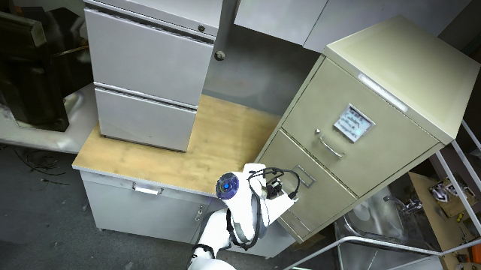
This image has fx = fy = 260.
Input: Ignore everything else; how wide is the paper note (mm)? Say it as you would aloud.
Output: seventy-seven millimetres
Input: Work out whether the paper note or the grey cabinet seen at <162, 219> is the more distant one.
Output: the grey cabinet
Input: How far apart are the paper note seen at <350, 121> and the grey cabinet seen at <162, 219> in real space, point to point (mm)? Say it as you would aloud.
Output: one thousand one hundred eighty-five millimetres
